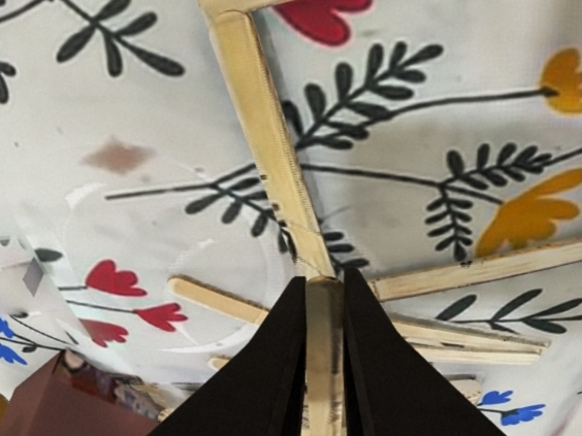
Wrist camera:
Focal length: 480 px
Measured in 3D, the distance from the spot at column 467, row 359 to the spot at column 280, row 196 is 114 millimeters.
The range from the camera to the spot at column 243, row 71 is 117 millimeters.
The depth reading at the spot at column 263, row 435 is 57 millimeters.
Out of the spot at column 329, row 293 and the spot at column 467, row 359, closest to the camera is the spot at column 329, row 293.
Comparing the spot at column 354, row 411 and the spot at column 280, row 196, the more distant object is the spot at column 280, row 196.
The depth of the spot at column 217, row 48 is 114 millimeters.
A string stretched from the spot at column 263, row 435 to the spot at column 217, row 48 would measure 92 millimeters.
